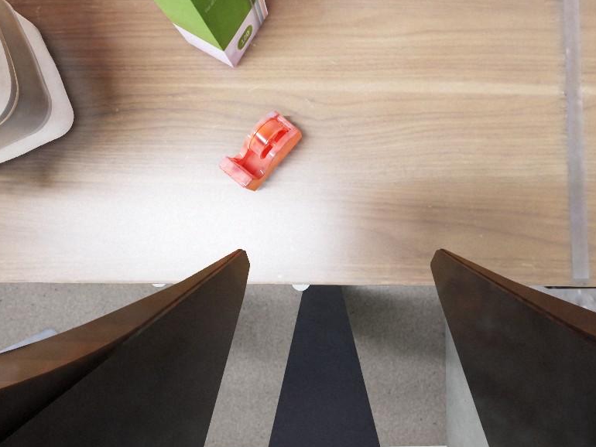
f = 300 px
Relative to the camera, is the surface at column 255, row 58 farther off than the red tape dispenser at column 272, row 127?
Yes
Which one is deeper in the image, the surface at column 486, row 34 or the surface at column 392, row 416?
The surface at column 392, row 416
The surface at column 32, row 276: less than 90 centimetres from camera?
Yes
i need the depth for the surface at column 76, row 21
34 centimetres
Estimate how far the surface at column 392, row 416 lies from the red tape dispenser at column 272, row 127 in the physical scene.
132 centimetres
